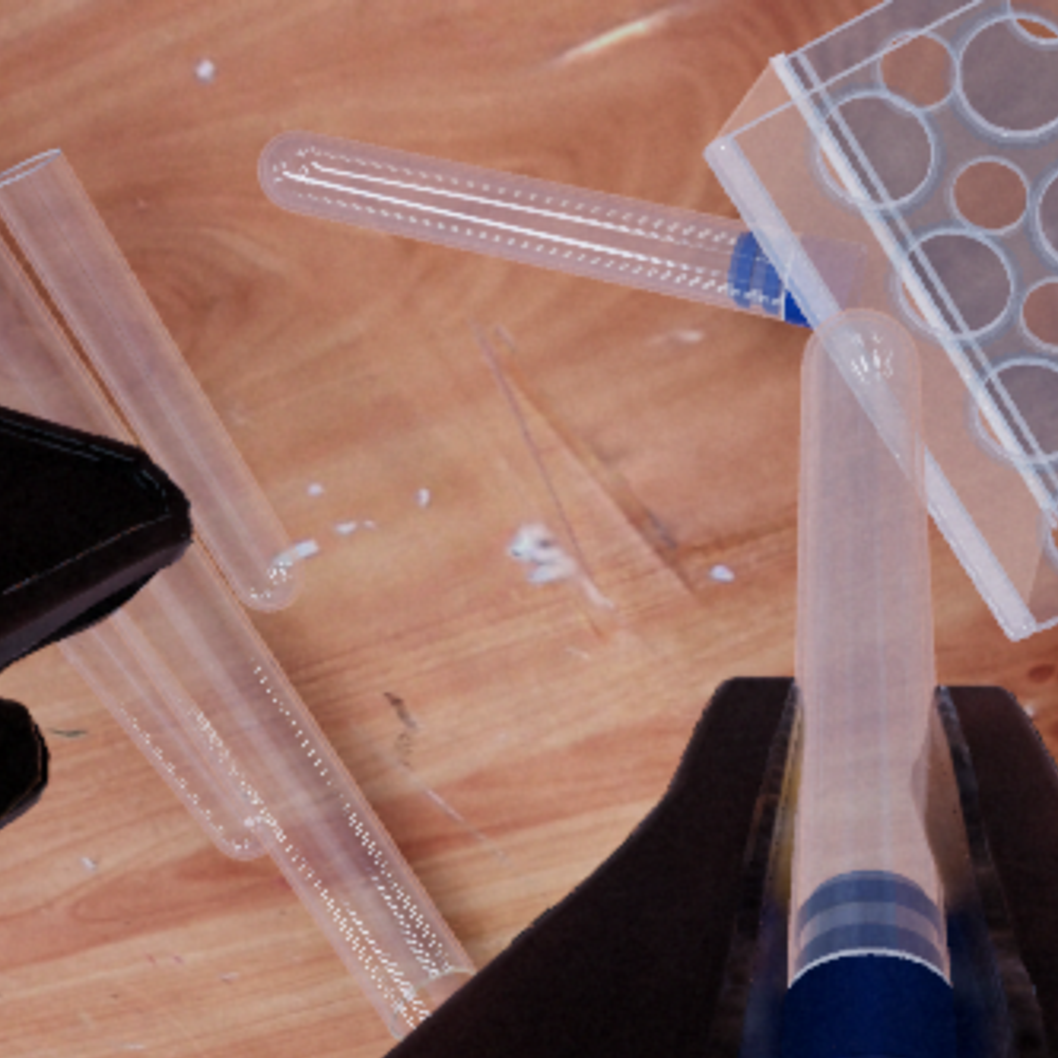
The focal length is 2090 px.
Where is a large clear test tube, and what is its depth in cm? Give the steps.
Location: (236, 722)
Edges: (248, 820), (339, 759)
Apparent size = √((339 − 248)² + (820 − 759)²) = 110 px
Real size ≈ 1.7 cm
Distance = focal length × real size ÷ apparent size = 2090 × 1.7 ÷ 110 = 32.3 cm
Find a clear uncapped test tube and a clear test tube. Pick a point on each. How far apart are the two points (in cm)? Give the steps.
Clear uncapped test tube: pixel (249, 544), depth ≈ 32.2 cm
Clear test tube: pixel (881, 500), depth ≈ 18.1 cm
Gap in the image plane ≈ 9.4 cm
Depth gap = 32.2 − 18.1 = 14.1 cm
Straight-line distance = √(gap in the image plane² + depth gap²) = √(9.4² + 14.1²) = 16.9 cm
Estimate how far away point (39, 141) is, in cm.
30.4
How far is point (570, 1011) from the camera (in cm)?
11.7
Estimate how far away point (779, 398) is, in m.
0.302
